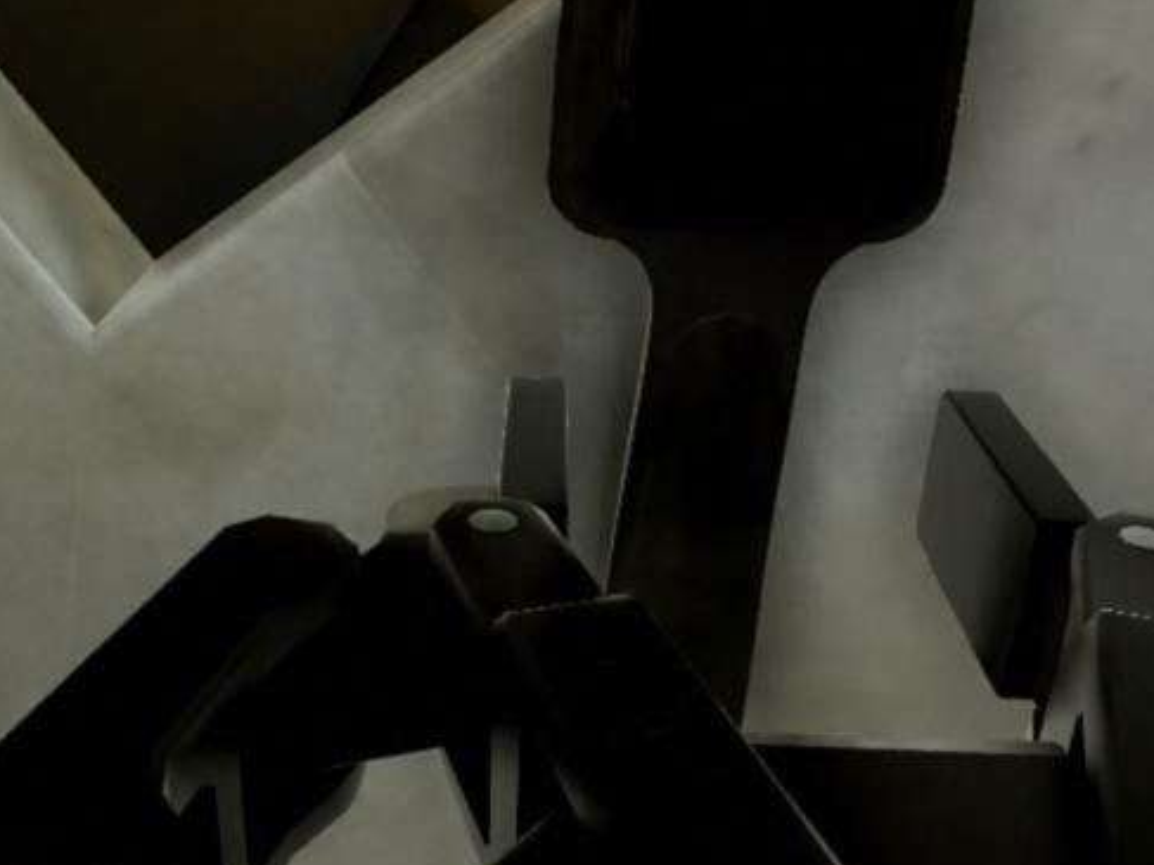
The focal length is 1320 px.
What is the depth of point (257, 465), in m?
0.192
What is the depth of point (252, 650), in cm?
10.5
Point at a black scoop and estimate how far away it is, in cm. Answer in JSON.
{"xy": [700, 117], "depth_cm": 16.7}
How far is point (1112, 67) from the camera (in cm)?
16.6
